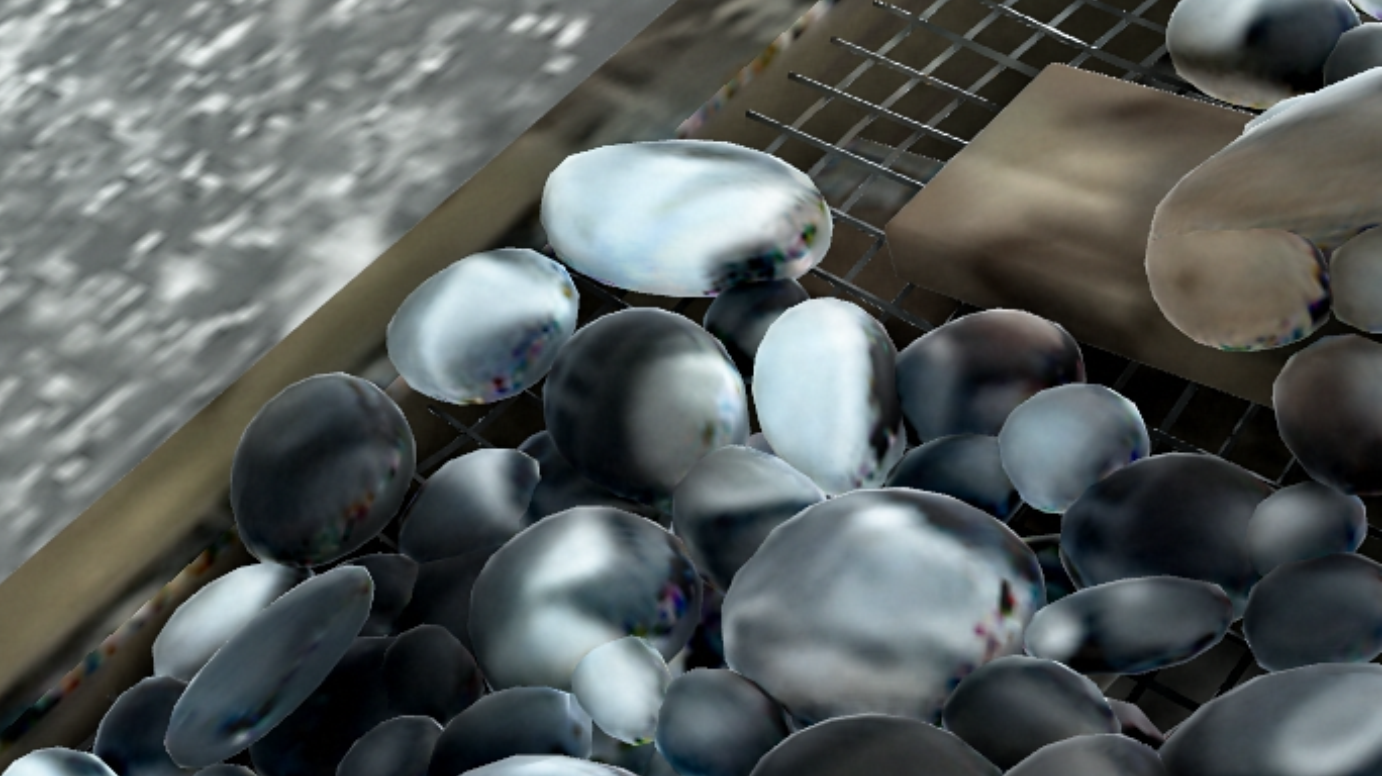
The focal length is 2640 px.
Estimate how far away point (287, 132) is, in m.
0.474
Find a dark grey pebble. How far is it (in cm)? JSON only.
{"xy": [295, 635], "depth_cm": 27.9}
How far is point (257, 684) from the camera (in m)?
0.275
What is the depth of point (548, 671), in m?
0.275
